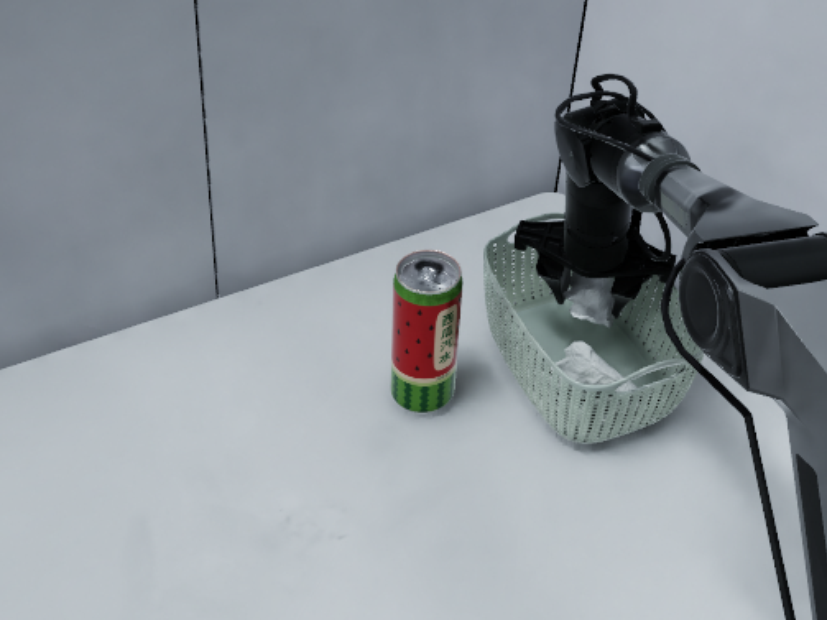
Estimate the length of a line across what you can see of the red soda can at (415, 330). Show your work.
Physical span ~ 5.6 cm
Edge pixels: (391, 330), (458, 332)
Span in pixels = sqrt((458 - 391)**2 + (332 - 330)**2) = 67 px
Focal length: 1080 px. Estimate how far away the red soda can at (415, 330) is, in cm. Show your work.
Depth = focal length * physical span / span in pixels = 1080 * 5.6 / 67 = 90.3 cm
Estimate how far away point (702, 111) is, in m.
1.005
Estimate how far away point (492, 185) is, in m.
1.181
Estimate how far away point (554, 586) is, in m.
0.829
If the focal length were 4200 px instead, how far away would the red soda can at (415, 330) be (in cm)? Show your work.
Depth = focal length * physical span / span in pixels = 4200 * 5.6 / 67 = 351.0 cm
